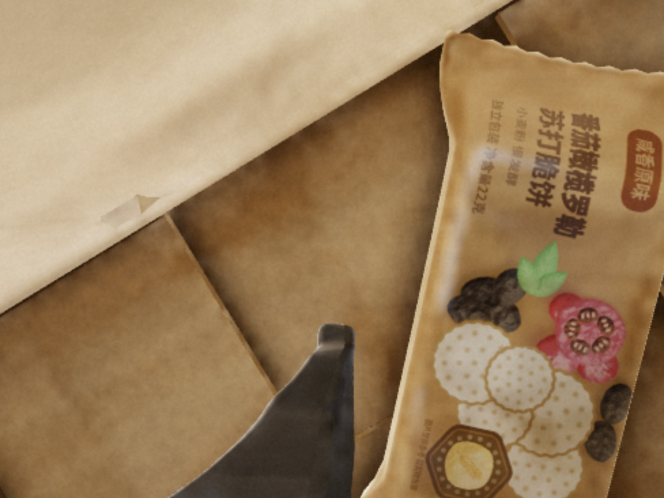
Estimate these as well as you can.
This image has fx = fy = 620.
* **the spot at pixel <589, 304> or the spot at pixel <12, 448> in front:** The spot at pixel <589, 304>
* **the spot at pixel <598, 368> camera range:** 143 mm
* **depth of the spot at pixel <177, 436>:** 168 mm
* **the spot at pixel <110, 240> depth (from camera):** 162 mm
